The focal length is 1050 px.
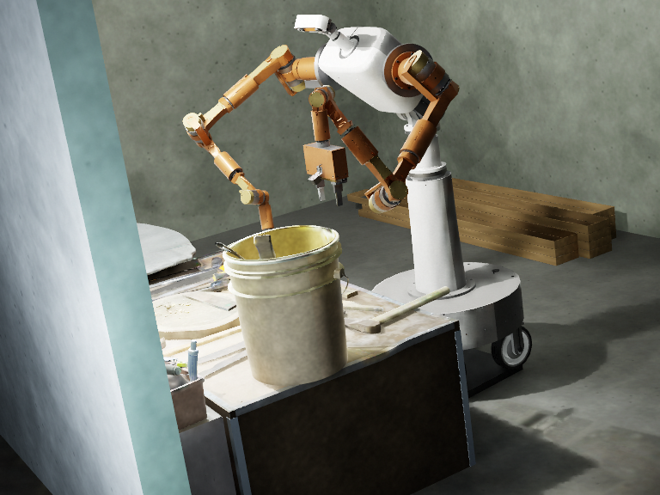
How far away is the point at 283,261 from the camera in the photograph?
271.5 cm

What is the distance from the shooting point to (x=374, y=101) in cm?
352.6

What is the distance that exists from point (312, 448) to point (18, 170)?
1.09m

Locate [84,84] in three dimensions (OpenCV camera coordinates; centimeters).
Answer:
(-53.7, -35.7, 229.4)

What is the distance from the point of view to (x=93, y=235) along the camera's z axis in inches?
93.01

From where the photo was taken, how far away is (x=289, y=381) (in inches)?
112.10

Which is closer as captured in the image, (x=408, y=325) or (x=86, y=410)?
(x=86, y=410)

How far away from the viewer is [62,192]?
2.42 m

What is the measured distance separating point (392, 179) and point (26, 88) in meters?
1.00

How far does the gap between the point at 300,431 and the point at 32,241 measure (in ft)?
2.91

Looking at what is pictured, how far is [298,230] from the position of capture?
3.02m

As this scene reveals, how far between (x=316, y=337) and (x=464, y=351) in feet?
4.39

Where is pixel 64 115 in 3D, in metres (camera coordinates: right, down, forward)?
(-0.579, -0.287, 2.281)

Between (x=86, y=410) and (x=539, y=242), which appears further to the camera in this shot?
(x=539, y=242)

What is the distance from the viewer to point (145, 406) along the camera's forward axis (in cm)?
250.4

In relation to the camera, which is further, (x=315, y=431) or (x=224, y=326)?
(x=224, y=326)

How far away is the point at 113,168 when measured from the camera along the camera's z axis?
2.36m
